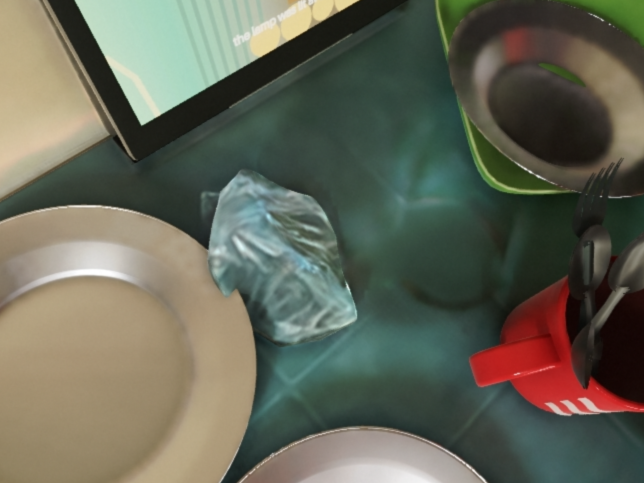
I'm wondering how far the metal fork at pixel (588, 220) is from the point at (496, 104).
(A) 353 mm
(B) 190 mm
(B)

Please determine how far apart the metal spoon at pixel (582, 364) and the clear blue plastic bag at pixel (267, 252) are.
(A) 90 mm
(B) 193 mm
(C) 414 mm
(B)

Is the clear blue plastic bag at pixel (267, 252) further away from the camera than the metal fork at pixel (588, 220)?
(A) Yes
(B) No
(A)

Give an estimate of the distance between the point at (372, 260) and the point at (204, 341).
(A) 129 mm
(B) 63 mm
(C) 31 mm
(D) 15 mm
(A)

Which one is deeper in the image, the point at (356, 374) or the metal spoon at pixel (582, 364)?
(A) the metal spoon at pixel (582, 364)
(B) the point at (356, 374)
(B)

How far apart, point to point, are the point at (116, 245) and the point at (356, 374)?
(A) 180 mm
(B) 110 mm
(A)

